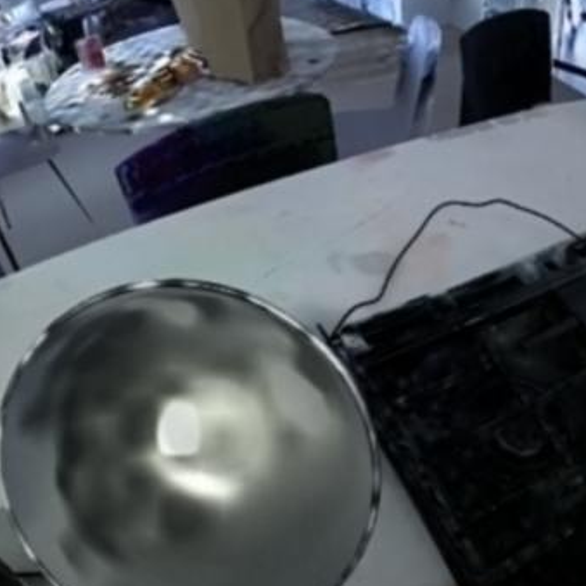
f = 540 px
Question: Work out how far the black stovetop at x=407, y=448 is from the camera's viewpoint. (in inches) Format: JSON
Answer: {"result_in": 18.7}

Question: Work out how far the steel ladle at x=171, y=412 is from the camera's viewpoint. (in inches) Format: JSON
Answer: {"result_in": 4.7}

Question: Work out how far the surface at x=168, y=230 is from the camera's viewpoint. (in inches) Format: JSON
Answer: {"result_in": 30.1}

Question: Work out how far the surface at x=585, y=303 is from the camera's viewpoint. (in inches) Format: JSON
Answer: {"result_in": 22.8}

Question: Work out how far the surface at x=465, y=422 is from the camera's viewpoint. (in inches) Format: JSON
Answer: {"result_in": 20.7}

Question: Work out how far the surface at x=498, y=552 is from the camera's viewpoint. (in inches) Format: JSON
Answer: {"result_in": 17.1}

